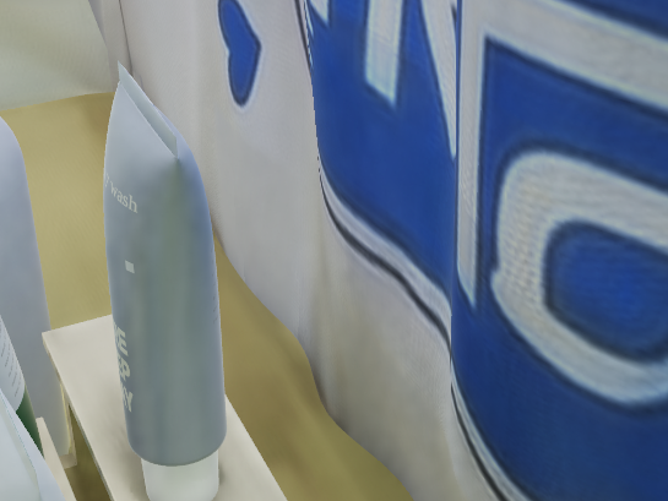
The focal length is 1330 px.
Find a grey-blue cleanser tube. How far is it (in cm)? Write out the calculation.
Position in the image: (162, 346)
Endpoints: (106, 267), (215, 256)
Apparent size = √((215 - 106)² + (267 - 256)²) = 110 px
Real size ≈ 3.0 cm
Distance = focal length × real size / apparent size = 1330 × 3.0 / 110 = 36.3 cm
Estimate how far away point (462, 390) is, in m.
0.415
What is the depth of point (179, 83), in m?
0.762
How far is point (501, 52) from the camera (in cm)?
32.0
